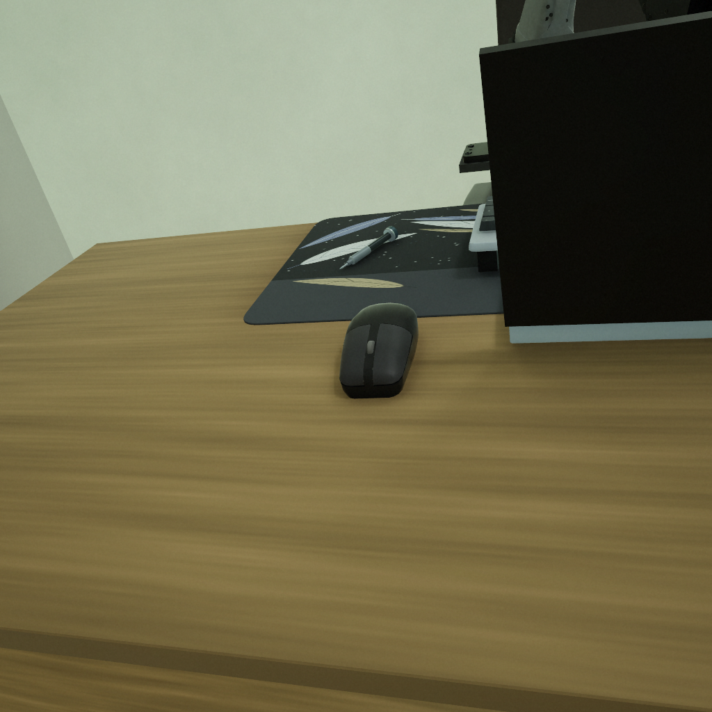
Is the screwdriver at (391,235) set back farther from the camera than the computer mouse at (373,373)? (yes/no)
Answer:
yes
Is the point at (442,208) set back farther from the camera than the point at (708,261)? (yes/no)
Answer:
yes
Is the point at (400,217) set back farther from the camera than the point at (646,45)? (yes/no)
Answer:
yes
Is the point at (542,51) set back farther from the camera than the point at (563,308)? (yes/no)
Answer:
no
